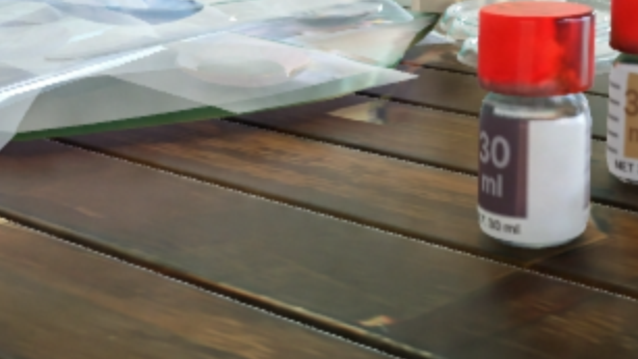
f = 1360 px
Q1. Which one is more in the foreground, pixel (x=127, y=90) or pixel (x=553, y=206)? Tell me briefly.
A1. I'd say pixel (x=553, y=206).

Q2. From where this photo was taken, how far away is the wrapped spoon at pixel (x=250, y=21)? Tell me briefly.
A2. Estimated at 18.6 inches.

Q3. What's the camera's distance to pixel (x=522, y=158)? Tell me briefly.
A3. Roughly 11.5 inches.

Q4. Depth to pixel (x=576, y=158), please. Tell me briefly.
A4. About 11.6 inches from the camera.

